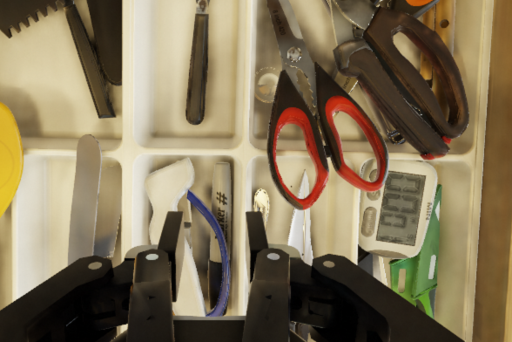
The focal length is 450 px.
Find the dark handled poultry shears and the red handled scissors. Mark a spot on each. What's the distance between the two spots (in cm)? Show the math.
Dark handled poultry shears: at (399, 105), depth ≈ 34.4 cm
Red handled scissors: at (326, 102), depth ≈ 35.8 cm
Offset across the image ≈ 5.3 cm
Depth offset = 35.8 - 34.4 = 1.4 cm
Total distance = sqrt(offset across the image^2 + depth offset^2) = sqrt(5.3^2 + 1.4^2) = 5.5 cm
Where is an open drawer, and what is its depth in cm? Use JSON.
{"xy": [505, 334], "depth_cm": 32.8}
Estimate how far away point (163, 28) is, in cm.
40.5
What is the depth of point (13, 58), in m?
0.410
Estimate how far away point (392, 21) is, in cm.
34.8
